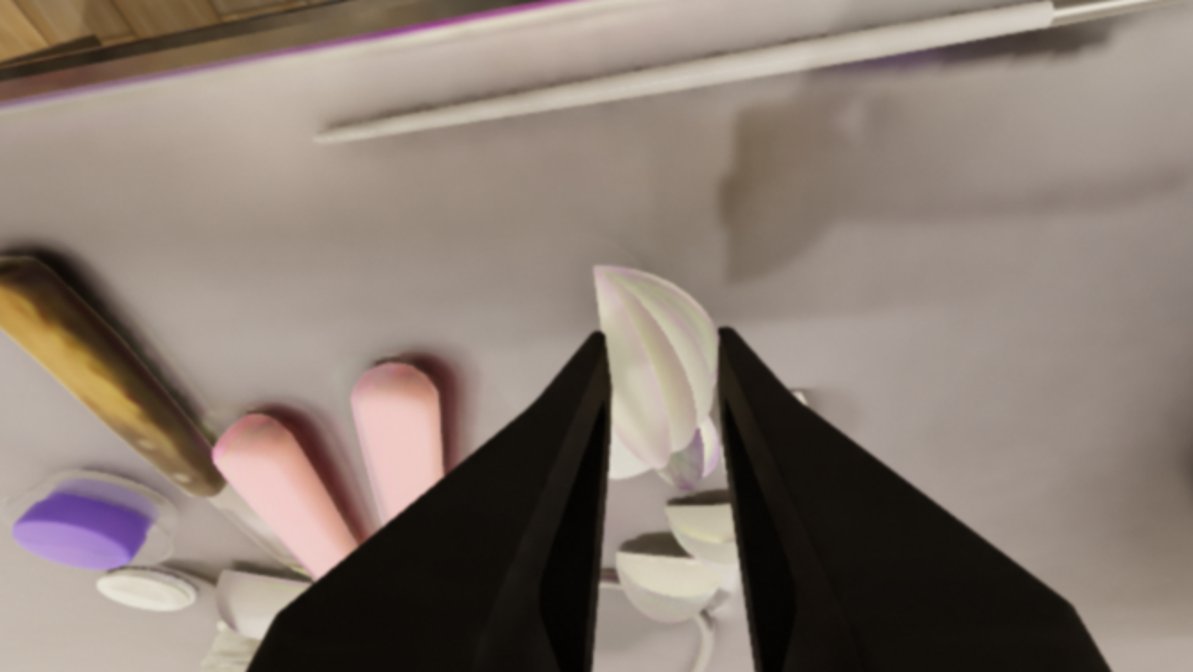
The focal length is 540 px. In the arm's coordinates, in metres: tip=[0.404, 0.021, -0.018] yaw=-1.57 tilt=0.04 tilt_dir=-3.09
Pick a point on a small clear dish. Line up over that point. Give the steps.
Small clear dish: pixel (86, 482)
Going straight down, the gripper lands at: (660, 248)
Error right in the image ≈ -0.226 m
Error up in the image ≈ -0.096 m
Image right, in the arm's axes = (cos(yaw), sin(yaw)) = (cos(-1.57), sin(-1.57)) = (0.001, -1.000)
Image up, in the arm's axes = (-sin(yaw), cos(yaw)) = (1.000, 0.001)
Move = error right × image right + error up × image up = -0.226 × (0.001, -1.000) + (-0.096) × (1.000, 0.001) = (-0.096, 0.226) m
New position = tip + move = (0.404, 0.021) + (-0.096, 0.226) = (0.308, 0.247) m
Length of the move = √((-0.096)² + 0.226²) = 0.246 m
Lined up before moving (within 0.02 m)? 0.246 ≥ 0.02, so no
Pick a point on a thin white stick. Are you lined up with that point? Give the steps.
Thin white stick: pixel (720, 65)
Going straight down, the gripper lands at: (660, 248)
Error right in the image ≈ 0.015 m
Error up in the image ≈ 0.050 m
Image right, in the arm's axes = (cos(yaw), sin(yaw)) = (cos(-1.57), sin(-1.57)) = (0.001, -1.000)
Image up, in the arm's axes = (-sin(yaw), cos(yaw)) = (1.000, 0.001)
Move = error right × image right + error up × image up = 0.015 × (0.001, -1.000) + 0.050 × (1.000, 0.001) = (0.050, -0.015) m
New position = tip + move = (0.404, 0.021) + (0.050, -0.015) = (0.454, 0.006) m
Length of the move = √(0.050² + (-0.015)²) = 0.052 m
Lined up (within 0.02 m)? 0.052 ≥ 0.02, so no
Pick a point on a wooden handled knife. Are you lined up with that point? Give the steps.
Wooden handled knife: pixel (106, 387)
Going straight down, the gripper lands at: (660, 248)
Error right in the image ≈ -0.173 m
Error up in the image ≈ -0.037 m
Image right, in the arm's axes = (cos(yaw), sin(yaw)) = (cos(-1.57), sin(-1.57)) = (0.001, -1.000)
Image up, in the arm's axes = (-sin(yaw), cos(yaw)) = (1.000, 0.001)
Move = error right × image right + error up × image up = -0.173 × (0.001, -1.000) + (-0.037) × (1.000, 0.001) = (-0.037, 0.173) m
New position = tip + move = (0.404, 0.021) + (-0.037, 0.173) = (0.367, 0.194) m
Length of the move = √((-0.037)² + 0.173²) = 0.177 m
Lined up (within 0.02 m)? 0.177 ≥ 0.02, so no
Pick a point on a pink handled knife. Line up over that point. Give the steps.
Pink handled knife: pixel (246, 459)
Going straight down, the gripper lands at: (660, 248)
Error right in the image ≈ -0.143 m
Error up in the image ≈ -0.069 m
Image right, in the arm's axes = (cos(yaw), sin(yaw)) = (cos(-1.57), sin(-1.57)) = (0.001, -1.000)
Image up, in the arm's axes = (-sin(yaw), cos(yaw)) = (1.000, 0.001)
Move = error right × image right + error up × image up = -0.143 × (0.001, -1.000) + (-0.069) × (1.000, 0.001) = (-0.069, 0.143) m
New position = tip + move = (0.404, 0.021) + (-0.069, 0.143) = (0.335, 0.164) m
Length of the move = √((-0.069)² + 0.143²) = 0.159 m
Lined up before moving (within 0.02 m)? 0.159 ≥ 0.02, so no
